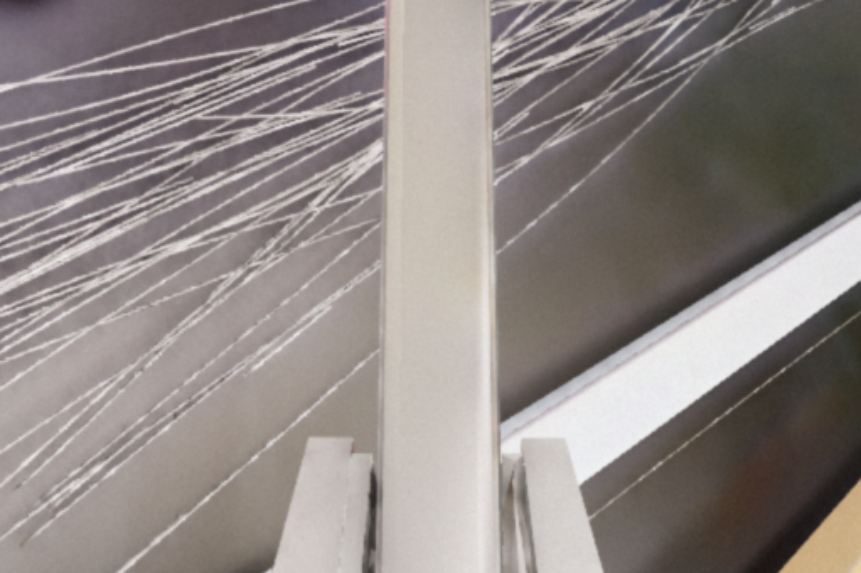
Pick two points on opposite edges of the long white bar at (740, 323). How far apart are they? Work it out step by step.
Real size: about 2.9 cm
Edge pixels: (719, 288), (759, 353)
Size in the image = sqrt((759 - 719)^2 + (353 - 288)^2) = 76 px
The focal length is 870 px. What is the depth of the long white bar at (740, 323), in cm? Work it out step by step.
Depth = focal length * real size / size in the image = 870 * 2.9 / 76 = 33.2 cm
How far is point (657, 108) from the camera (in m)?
0.340
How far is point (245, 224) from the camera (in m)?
0.242
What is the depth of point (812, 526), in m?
0.343
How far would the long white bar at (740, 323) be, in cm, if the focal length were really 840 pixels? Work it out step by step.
Depth = focal length * real size / size in the image = 840 * 2.9 / 76 = 32.1 cm
